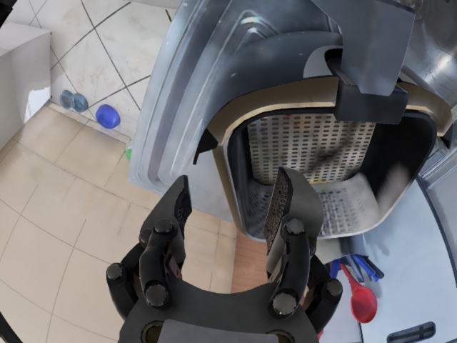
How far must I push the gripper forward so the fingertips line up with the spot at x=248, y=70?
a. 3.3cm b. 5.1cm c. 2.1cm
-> b
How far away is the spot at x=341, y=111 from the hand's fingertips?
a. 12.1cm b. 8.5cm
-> b
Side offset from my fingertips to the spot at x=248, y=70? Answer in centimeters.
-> Right 1.0cm
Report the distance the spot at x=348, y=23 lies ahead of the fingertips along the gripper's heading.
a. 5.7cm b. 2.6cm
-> b
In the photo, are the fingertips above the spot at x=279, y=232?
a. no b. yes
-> b
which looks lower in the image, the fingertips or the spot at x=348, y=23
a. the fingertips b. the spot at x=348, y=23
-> a
